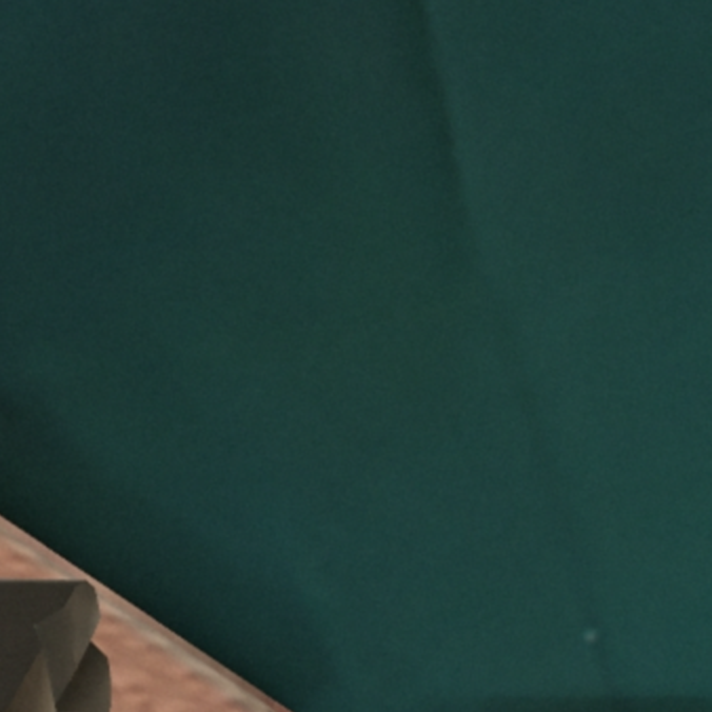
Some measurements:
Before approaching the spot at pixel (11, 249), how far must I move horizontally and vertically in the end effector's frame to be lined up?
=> left by 14.2 cm, down by 3.1 cm
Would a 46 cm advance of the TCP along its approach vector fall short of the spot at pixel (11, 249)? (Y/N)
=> N
